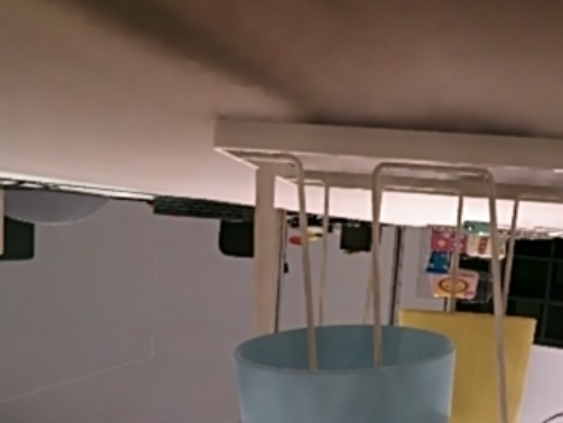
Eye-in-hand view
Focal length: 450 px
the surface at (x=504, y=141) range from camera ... 14 cm
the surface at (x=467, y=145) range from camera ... 14 cm
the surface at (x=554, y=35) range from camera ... 7 cm
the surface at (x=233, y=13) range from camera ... 8 cm
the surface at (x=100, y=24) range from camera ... 10 cm
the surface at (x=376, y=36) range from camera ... 8 cm
